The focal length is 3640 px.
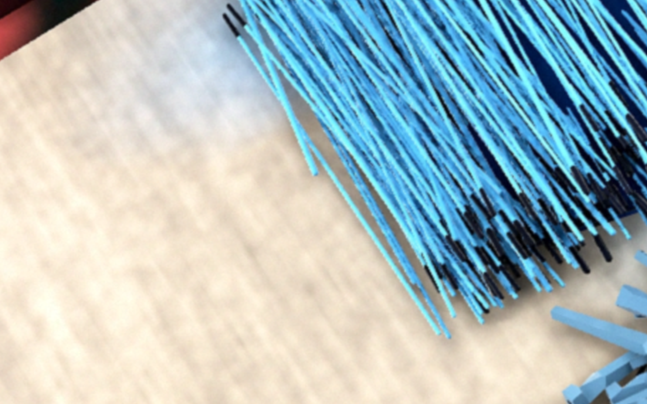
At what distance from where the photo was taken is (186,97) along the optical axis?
246.9cm

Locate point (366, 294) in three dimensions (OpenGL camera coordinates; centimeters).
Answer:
(2.8, -6.0, -235.7)

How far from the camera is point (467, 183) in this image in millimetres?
2347

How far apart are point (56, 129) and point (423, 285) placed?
29.8 centimetres

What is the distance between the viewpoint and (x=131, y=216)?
243.1 centimetres

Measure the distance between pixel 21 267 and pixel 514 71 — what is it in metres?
0.355

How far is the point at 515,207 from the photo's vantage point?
2331 mm

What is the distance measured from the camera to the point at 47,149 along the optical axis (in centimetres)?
247.5

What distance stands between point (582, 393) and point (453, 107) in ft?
0.755

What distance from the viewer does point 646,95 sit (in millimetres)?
2330

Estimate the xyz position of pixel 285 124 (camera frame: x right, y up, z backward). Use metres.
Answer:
(-0.025, 0.052, -2.439)

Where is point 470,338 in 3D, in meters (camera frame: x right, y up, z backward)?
(0.094, -0.087, -2.322)

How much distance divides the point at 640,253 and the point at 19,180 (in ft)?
1.453

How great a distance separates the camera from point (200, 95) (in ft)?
8.094

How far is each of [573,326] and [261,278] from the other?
21.9cm

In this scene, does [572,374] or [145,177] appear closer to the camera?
[572,374]

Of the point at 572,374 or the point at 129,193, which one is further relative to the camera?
the point at 129,193

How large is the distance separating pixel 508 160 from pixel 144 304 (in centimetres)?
26.2

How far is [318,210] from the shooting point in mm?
2398

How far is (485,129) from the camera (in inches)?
92.19
